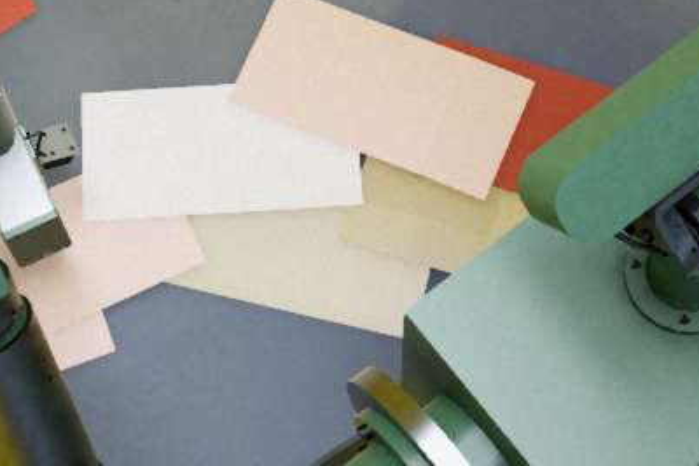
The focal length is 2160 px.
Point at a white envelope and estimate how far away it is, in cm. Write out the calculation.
Pixel: (221, 143)
Opposite edges: (82, 157), (333, 142)
Apparent span = sqrt((333 - 82)**2 + (157 - 142)**2) = 251 px
True span ~ 19.9 cm
Depth = focal length * true span / apparent span = 2160 * 19.9 / 251 = 171.3 cm
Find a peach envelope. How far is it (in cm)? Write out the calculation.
Pixel: (367, 84)
Opposite edges: (255, 42), (510, 141)
Apparent span = sqrt((510 - 255)**2 + (141 - 42)**2) = 274 px
True span ~ 21.8 cm
Depth = focal length * true span / apparent span = 2160 * 21.8 / 274 = 171.9 cm
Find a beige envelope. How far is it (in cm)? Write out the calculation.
Pixel: (282, 253)
Opposite edges: (192, 229), (426, 284)
Apparent span = sqrt((426 - 192)**2 + (284 - 229)**2) = 240 px
True span ~ 18.6 cm
Depth = focal length * true span / apparent span = 2160 * 18.6 / 240 = 167.4 cm
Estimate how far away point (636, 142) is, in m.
1.041
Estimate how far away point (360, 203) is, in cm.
167.5
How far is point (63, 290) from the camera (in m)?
1.669
